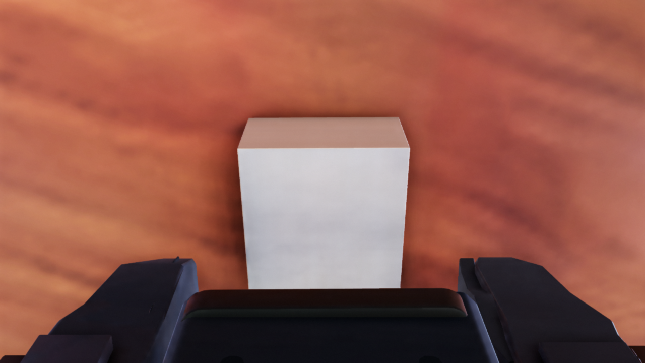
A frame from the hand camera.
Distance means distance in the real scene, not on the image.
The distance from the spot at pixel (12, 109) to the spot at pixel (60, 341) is sixty-one millimetres.
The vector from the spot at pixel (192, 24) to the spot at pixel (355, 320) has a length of eighty-six millimetres.
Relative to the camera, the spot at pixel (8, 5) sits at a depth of one hundred thirty millimetres.
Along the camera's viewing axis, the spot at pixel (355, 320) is sixty-two millimetres out.
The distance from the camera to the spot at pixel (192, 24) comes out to one hundred thirty-one millimetres.
